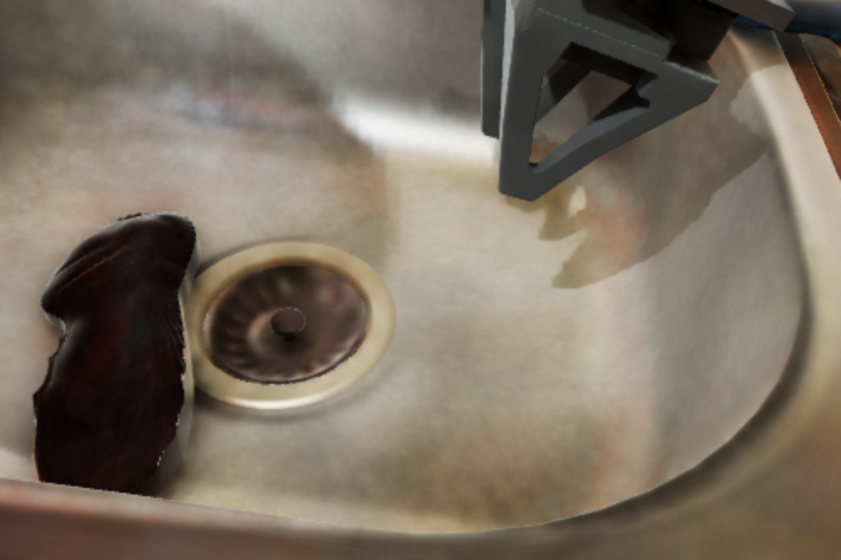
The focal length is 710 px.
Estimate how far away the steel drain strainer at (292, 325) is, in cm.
32.9
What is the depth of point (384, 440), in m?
0.301
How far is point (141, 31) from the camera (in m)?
0.402
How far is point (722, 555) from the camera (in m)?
0.145
